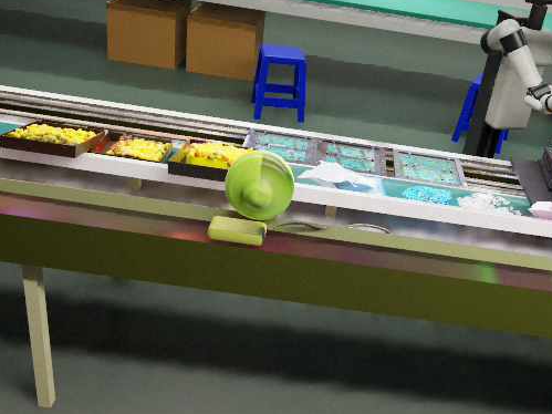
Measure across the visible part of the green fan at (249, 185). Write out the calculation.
Physical size ≈ 18.6 cm
Edges: (224, 185), (294, 185)
Apparent size = 294 - 224 = 70 px
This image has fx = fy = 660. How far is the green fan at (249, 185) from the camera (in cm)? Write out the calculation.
Distance from the camera = focal length * physical size / apparent size = 660 * 18.6 / 70 = 175.4 cm
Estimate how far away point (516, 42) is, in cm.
240.5
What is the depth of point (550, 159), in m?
2.427
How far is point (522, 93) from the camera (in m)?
2.673
